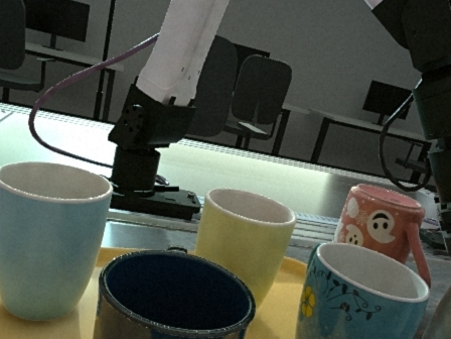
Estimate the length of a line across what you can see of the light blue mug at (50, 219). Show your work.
True span ≈ 12.4 cm
Opposite edges: (44, 320), (54, 162)
Apparent span = √((54 - 44)² + (320 - 162)²) = 158 px
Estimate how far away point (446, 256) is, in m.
0.738
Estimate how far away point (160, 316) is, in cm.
30.0
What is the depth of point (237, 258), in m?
0.346
